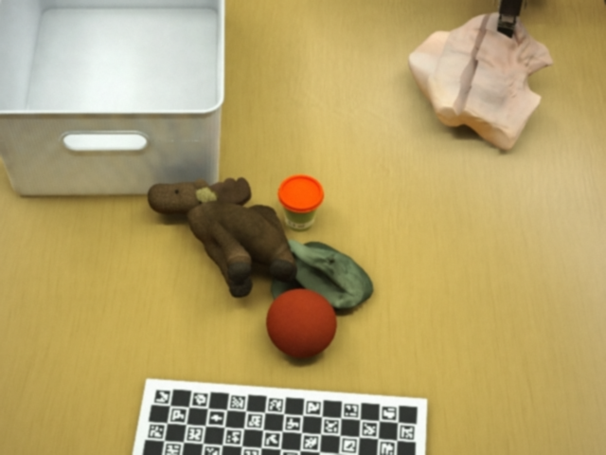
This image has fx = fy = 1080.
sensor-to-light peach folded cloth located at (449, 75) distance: 142 cm.
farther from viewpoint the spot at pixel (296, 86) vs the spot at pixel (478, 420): The spot at pixel (296, 86).
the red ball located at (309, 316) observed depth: 119 cm.
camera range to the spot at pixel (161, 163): 132 cm.
